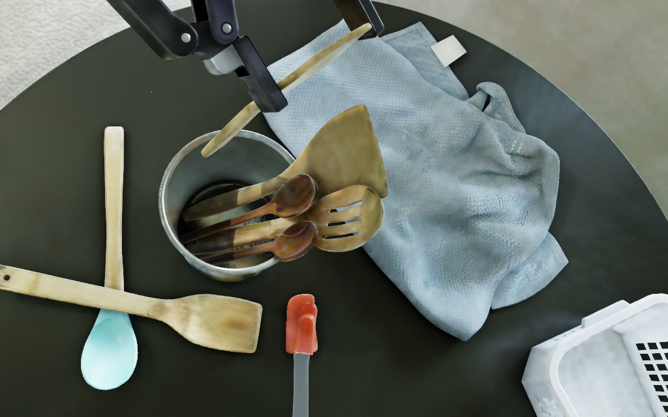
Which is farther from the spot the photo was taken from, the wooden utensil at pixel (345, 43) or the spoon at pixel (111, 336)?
spoon
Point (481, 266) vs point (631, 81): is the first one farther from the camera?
no
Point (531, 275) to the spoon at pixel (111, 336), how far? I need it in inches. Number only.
20.9
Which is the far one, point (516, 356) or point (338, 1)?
point (516, 356)
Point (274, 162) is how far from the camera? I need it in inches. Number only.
24.7
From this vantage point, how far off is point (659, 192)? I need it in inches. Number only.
51.0
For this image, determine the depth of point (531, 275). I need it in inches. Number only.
30.9
